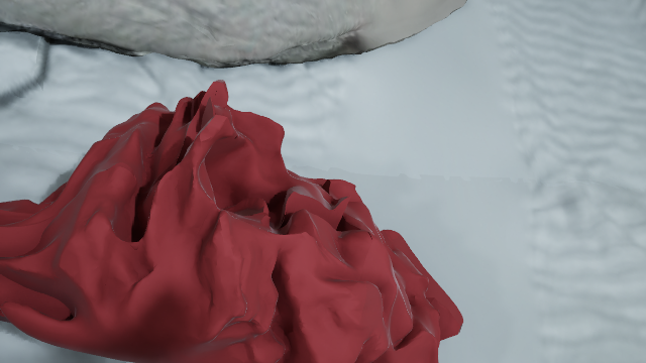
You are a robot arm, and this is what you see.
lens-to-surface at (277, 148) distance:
33.7 centimeters.
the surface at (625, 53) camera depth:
66.6 centimeters.
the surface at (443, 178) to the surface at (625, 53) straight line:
31.2 centimeters.
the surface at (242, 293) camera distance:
24.4 centimeters.
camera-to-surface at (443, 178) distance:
50.1 centimeters.
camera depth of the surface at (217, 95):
28.8 centimeters.
